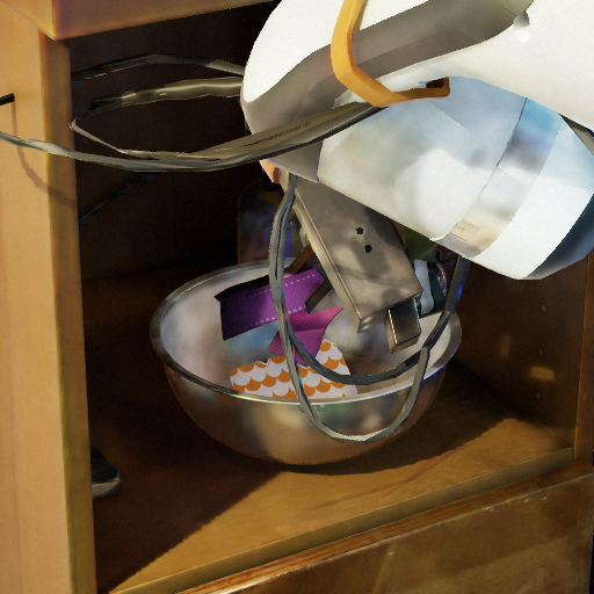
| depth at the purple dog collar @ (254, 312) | 1.23 m |
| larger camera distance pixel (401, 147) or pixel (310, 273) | Pixel (310, 273) |
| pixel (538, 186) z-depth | 0.92 m |
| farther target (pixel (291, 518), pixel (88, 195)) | Pixel (88, 195) |
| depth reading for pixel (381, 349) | 1.38 m |
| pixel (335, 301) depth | 1.21 m |
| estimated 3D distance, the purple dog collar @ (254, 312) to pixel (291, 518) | 0.13 m |
